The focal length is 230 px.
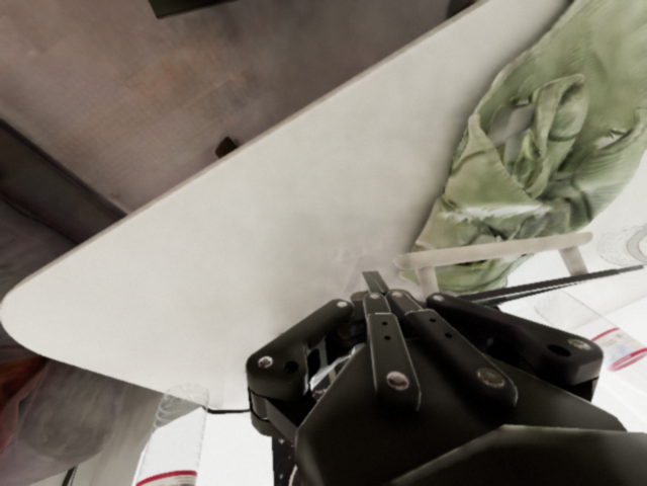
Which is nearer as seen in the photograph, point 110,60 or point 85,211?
point 110,60

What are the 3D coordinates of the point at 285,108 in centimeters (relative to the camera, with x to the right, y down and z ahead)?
(-13.5, -47.7, 80.2)

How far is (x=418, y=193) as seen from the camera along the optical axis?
0.767 feet

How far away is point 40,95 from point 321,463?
1113 millimetres

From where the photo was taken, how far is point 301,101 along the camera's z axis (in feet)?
2.63

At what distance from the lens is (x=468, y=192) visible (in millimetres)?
203

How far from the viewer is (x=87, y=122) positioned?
27.67 inches

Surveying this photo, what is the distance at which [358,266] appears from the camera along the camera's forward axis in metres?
0.28

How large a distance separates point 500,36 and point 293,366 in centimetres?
26.0

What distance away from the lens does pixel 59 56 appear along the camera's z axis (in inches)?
24.13

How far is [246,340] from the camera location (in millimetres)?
309

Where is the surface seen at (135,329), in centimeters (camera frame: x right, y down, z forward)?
(-20.9, 9.6, 25.1)

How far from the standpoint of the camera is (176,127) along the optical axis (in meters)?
0.76

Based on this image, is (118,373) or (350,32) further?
(350,32)

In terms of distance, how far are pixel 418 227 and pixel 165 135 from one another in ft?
2.93

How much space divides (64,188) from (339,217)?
94.2 centimetres

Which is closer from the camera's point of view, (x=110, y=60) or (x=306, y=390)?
(x=306, y=390)

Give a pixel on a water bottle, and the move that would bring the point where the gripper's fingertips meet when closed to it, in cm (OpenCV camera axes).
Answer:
(184, 410), offset (-22.0, 19.5, 13.6)
